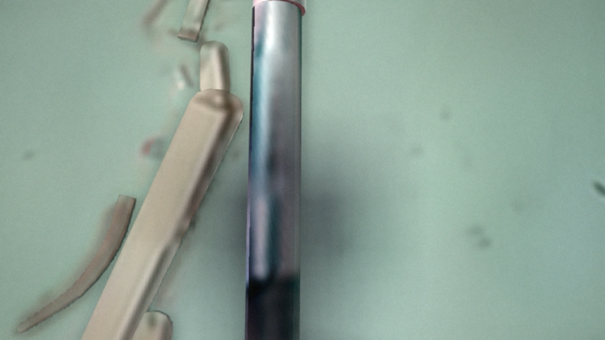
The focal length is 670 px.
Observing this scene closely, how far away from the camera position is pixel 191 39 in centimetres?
18.1

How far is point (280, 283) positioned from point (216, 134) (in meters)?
0.071

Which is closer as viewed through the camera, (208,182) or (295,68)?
(295,68)

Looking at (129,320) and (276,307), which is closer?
(276,307)

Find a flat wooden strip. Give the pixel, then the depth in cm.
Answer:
(191, 29), 18.2 cm

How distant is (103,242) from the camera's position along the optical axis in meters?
0.165

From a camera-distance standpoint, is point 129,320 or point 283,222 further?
point 129,320

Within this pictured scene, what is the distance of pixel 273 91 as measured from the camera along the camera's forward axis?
4.65 inches

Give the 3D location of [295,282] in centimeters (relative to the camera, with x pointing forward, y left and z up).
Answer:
(11.3, 0.1, -1.9)

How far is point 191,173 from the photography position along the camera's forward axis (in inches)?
6.73

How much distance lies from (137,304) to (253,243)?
6.3 centimetres

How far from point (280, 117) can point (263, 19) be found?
0.063ft

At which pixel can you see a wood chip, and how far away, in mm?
(214,77), 177 mm

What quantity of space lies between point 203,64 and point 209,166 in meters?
0.028

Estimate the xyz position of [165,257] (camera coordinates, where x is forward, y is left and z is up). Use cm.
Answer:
(16.6, 3.4, -2.2)

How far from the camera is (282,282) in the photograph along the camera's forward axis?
0.365 ft

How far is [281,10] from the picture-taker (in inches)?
4.80

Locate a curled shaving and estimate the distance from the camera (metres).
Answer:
(121, 214), 0.167 metres

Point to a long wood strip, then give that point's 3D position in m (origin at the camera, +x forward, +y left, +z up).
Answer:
[121, 303], at (0.163, 0.044, -0.032)

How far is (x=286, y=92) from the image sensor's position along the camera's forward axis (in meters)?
0.119

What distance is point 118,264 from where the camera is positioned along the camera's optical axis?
165mm

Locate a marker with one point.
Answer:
[272, 216]
